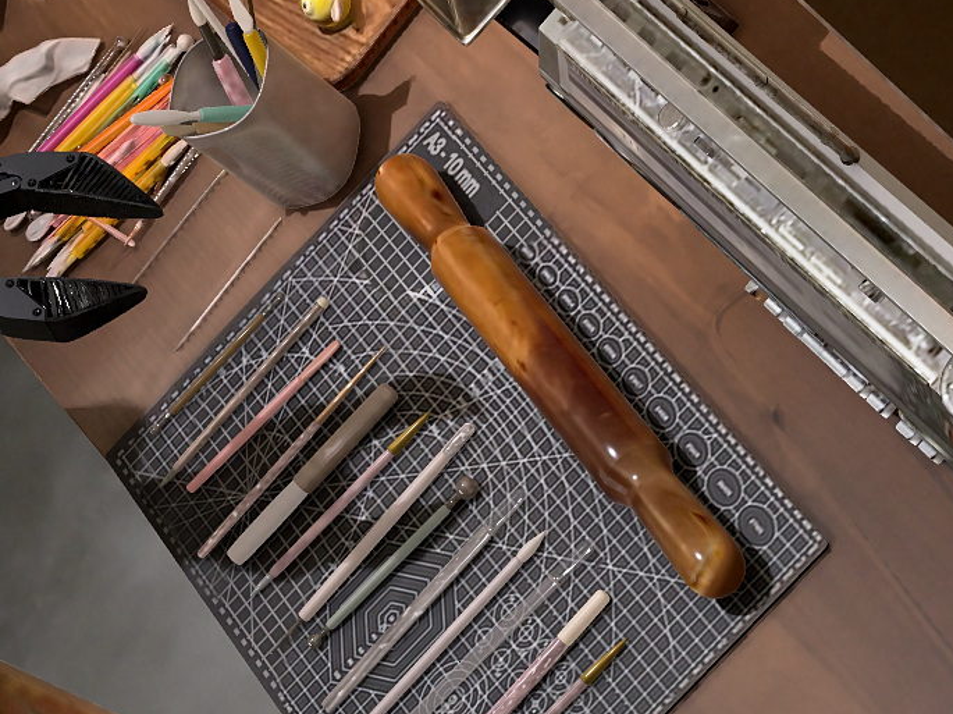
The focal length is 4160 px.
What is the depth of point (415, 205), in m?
2.427
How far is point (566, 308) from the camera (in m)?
2.375
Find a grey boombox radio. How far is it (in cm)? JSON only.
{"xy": [909, 269], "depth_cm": 205.4}
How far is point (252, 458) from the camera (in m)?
2.470
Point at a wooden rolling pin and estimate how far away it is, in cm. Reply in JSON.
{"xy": [667, 504], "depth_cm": 222.5}
